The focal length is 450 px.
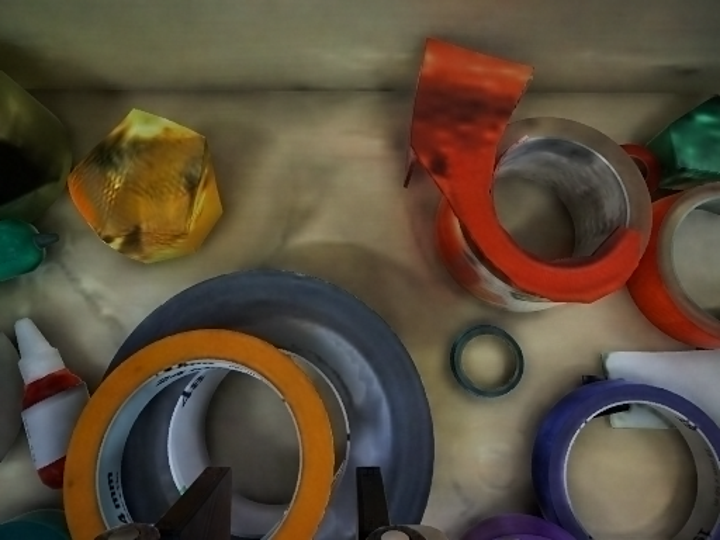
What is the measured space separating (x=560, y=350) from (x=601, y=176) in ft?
0.314

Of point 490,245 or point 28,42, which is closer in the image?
point 490,245

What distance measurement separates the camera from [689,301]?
0.763 ft

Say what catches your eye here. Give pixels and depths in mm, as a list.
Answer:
- blue tape roll (561, 425): 225 mm
- small blue ring (456, 367): 242 mm
- red tape dispenser (447, 99): 223 mm
- orange tape roll (116, 401): 179 mm
- yellow faceted polyhedron (149, 179): 221 mm

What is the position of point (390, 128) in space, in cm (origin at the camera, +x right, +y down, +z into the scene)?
(1.9, -8.7, 27.9)

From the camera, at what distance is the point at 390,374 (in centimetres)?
20.1

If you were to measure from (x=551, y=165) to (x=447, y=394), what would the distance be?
0.138 metres

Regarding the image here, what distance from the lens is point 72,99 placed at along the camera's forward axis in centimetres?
28.2

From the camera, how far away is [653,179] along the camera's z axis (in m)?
0.259

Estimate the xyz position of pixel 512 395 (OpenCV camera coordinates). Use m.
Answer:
(0.083, 0.068, 0.246)

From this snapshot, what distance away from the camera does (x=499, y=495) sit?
0.235 metres

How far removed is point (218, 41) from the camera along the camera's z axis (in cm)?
24.0

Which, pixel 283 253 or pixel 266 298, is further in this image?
pixel 283 253

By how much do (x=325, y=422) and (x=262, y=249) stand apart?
118 millimetres

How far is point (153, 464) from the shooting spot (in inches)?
7.63

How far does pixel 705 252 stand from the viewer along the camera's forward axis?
10.36 inches

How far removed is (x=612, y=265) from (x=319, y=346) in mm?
138
